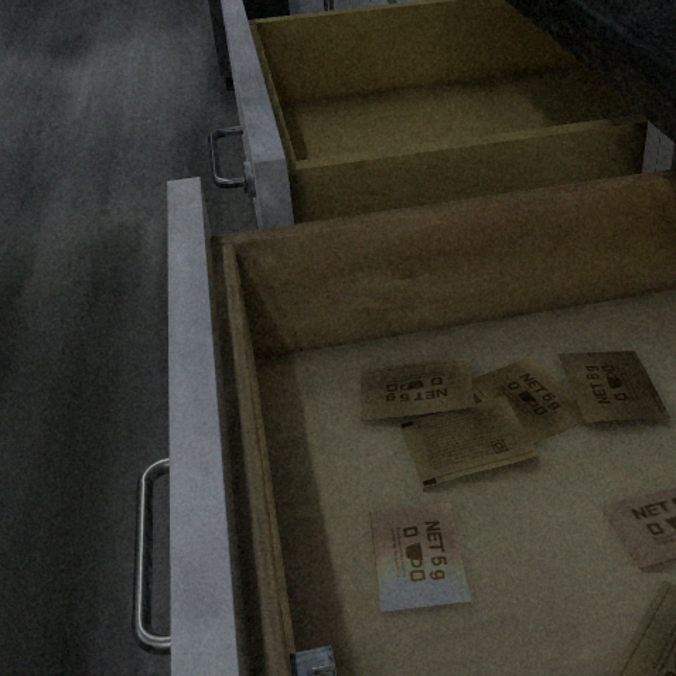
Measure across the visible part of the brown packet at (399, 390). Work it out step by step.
Real span ≈ 6.3 cm
Endpoints: (360, 395), (472, 381)
Span in pixels = √((472 − 360)² + (395 − 381)²) = 113 px
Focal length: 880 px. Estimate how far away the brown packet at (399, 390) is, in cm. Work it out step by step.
Distance from the camera = focal length × real span / span in pixels = 880 × 6.3 / 113 = 49.1 cm
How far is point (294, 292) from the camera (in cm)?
50.5
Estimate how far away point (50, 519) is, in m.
1.410
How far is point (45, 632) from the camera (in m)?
1.236
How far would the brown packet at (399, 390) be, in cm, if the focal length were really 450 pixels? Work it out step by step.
Distance from the camera = focal length × real span / span in pixels = 450 × 6.3 / 113 = 25.1 cm
